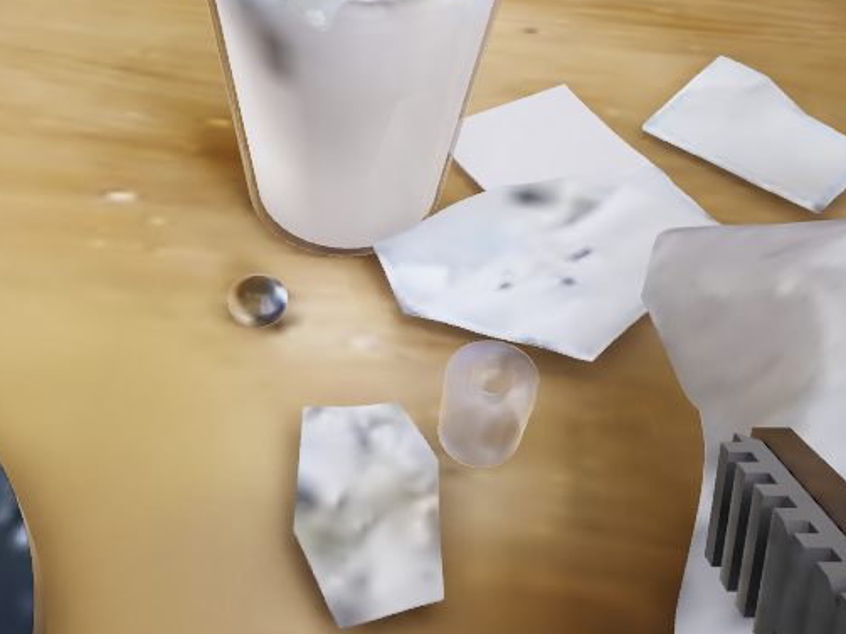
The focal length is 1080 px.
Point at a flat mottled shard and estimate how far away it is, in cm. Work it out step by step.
Location: (380, 530)
Endpoints: (294, 518), (438, 512)
Apparent size = √((438 − 294)² + (518 − 512)²) = 144 px
Actual size ≈ 3.5 cm
Depth = focal length × actual size / apparent size = 1080 × 3.5 / 144 = 26.2 cm
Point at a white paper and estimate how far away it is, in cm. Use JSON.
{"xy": [544, 192], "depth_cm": 33.8}
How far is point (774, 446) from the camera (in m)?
0.10
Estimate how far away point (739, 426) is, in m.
0.21
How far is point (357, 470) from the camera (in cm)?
27.1
